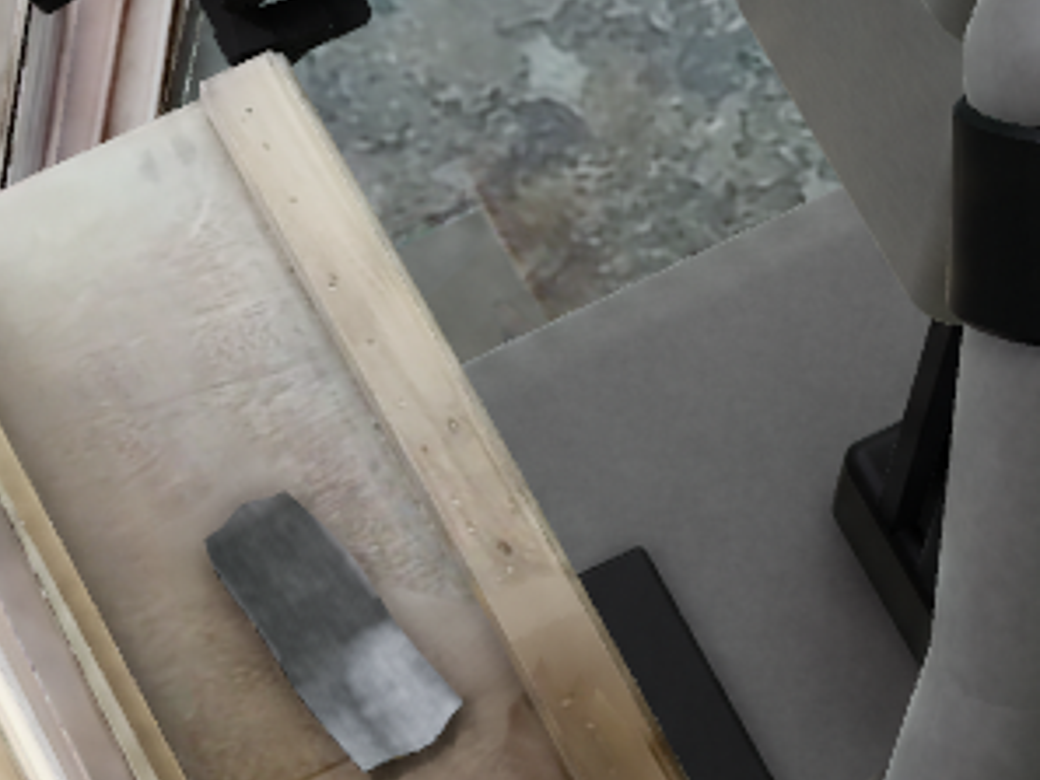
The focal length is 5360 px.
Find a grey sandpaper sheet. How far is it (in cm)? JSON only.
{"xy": [348, 659], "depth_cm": 200.5}
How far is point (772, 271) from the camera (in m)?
2.718
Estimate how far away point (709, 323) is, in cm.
270.9
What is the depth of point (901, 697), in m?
2.636
